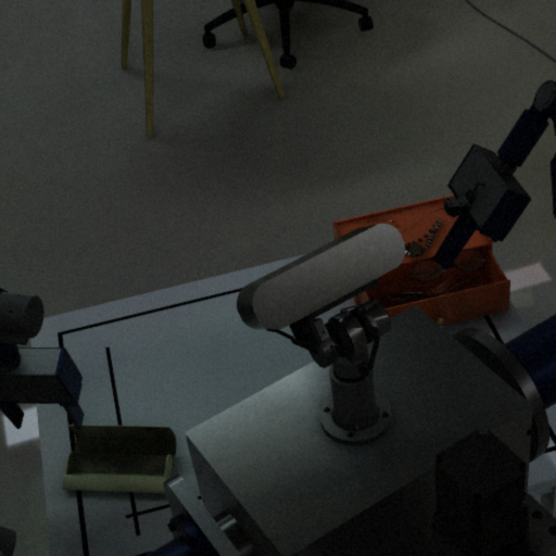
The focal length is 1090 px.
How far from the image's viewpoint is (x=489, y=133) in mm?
3568

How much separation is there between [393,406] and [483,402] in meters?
0.085

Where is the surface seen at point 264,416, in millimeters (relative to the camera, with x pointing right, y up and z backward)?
(-13, -134, -1054)

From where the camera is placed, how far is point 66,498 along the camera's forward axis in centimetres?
165.0

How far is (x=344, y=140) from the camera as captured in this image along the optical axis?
3.627 metres

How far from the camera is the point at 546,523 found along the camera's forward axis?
932 mm

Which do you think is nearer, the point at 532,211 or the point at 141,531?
the point at 141,531

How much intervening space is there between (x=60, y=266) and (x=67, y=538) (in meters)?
1.789

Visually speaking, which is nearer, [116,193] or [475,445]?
[475,445]

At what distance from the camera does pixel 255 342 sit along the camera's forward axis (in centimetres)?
185.5

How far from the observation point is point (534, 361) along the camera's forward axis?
1.136m

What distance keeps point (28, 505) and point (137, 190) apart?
4.082 feet

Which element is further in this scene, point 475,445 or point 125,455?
point 125,455

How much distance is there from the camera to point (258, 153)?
3626mm

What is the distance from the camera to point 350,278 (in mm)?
946

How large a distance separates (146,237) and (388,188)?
767 millimetres

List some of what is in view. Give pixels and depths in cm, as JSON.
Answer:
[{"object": "glossy brown ornament", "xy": [426, 293], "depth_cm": 185.9}]

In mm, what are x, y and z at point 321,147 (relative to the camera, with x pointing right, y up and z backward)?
(145, 433, -3614)
